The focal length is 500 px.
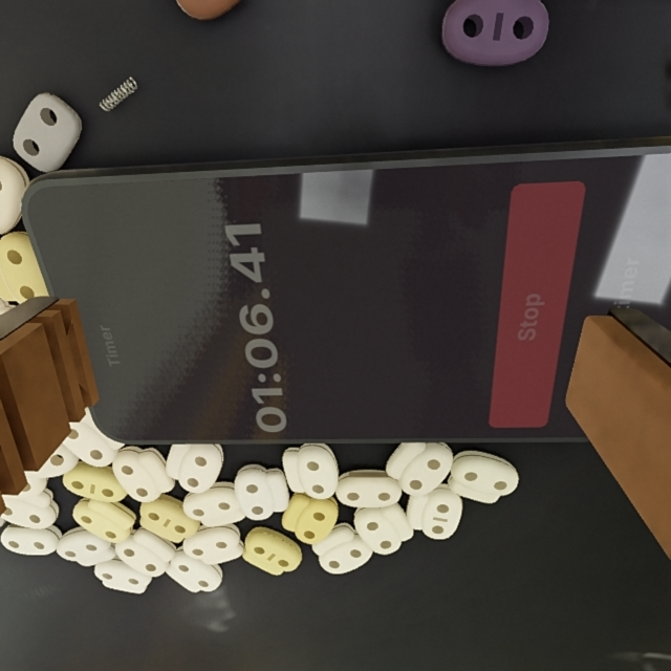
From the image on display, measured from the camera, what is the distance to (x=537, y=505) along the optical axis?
157 millimetres

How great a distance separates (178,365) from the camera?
131mm

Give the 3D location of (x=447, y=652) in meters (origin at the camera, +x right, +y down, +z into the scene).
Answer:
(0.043, 0.122, 0.194)

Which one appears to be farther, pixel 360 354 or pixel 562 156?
pixel 360 354

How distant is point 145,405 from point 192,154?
6.7 centimetres

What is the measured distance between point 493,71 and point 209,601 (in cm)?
19.4

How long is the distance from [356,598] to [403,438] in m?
0.082

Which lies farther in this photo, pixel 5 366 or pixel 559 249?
pixel 559 249

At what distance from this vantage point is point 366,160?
10.5 centimetres

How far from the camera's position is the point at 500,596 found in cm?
17.7

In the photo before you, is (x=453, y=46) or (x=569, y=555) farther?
(x=569, y=555)

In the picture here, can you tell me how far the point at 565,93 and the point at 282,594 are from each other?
0.179m

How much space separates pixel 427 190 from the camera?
106 millimetres

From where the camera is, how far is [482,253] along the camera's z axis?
112mm

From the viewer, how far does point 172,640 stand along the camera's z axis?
202 mm

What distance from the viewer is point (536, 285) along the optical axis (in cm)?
11.4

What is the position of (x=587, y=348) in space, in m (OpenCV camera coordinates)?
(0.033, 0.002, 0.066)
